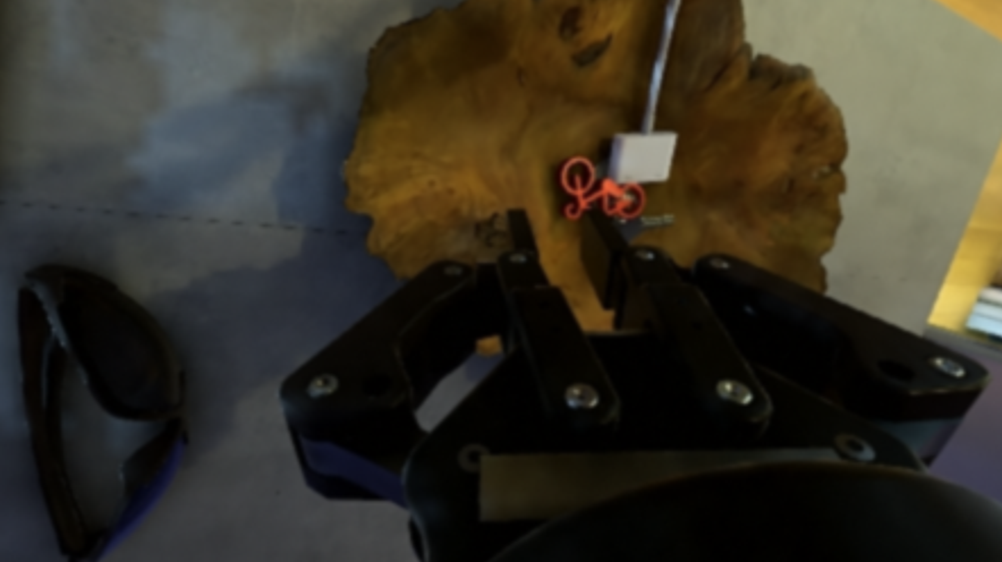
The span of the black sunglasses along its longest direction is 0.111 m.
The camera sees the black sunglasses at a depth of 0.180 m.
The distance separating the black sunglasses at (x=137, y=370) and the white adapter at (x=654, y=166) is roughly 0.265 m.
